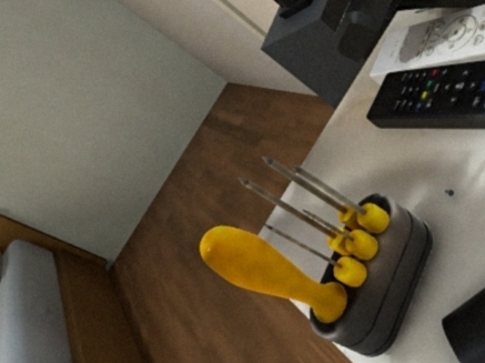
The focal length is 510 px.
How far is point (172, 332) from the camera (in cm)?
209.1
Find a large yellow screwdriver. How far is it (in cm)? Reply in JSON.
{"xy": [284, 276], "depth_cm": 28.1}
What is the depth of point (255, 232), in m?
1.988
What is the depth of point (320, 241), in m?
0.434
